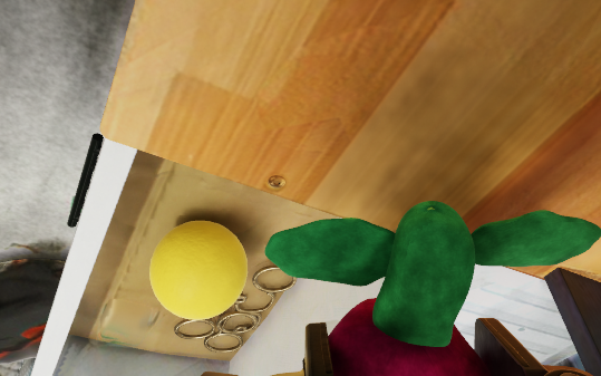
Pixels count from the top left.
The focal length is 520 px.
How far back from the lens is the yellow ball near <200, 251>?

Approx. 12.1 inches

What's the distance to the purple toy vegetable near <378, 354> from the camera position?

Approx. 5.3 inches

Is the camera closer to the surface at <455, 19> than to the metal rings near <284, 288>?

Yep

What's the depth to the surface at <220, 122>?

Approx. 6.5 inches

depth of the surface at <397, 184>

Approx. 7.4 inches

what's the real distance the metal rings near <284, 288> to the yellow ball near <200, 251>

Approx. 4.6 inches

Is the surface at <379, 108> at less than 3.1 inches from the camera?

Nope

